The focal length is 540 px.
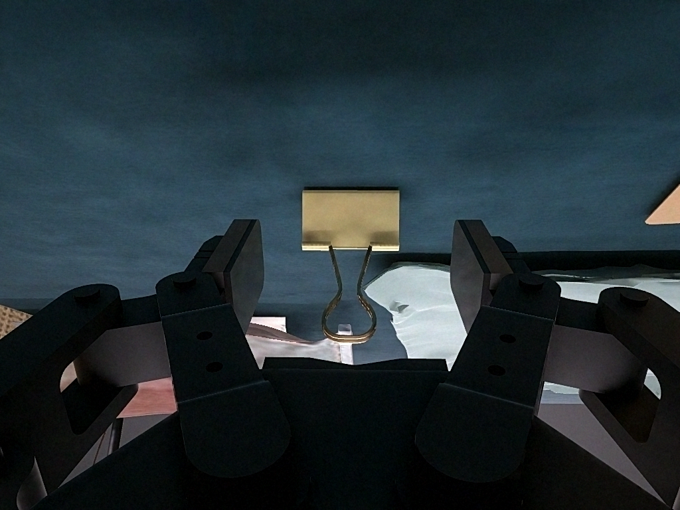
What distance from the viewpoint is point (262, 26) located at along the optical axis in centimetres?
11.0

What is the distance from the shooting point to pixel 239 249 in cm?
13.2

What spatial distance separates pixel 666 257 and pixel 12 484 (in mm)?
254

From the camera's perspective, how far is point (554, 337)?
0.354ft

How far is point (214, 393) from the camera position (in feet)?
0.24

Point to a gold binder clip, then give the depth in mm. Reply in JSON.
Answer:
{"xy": [376, 220], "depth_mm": 177}

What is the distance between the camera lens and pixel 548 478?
0.07 metres

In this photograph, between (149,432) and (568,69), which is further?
(568,69)

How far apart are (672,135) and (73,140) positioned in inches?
6.55

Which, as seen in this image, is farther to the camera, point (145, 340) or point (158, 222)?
point (158, 222)

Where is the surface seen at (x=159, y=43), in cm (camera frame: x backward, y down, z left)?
(-11.5, -4.5, 3.9)

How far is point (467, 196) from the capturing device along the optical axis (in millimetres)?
184

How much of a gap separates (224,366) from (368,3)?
7.3 cm

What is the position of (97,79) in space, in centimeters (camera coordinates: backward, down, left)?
(-12.7, -4.2, 5.7)

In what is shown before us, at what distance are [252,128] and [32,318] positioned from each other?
0.07 meters

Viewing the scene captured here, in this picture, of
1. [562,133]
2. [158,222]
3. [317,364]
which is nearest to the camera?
[317,364]

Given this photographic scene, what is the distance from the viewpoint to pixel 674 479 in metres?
0.09

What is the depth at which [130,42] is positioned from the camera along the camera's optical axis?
11.5 centimetres
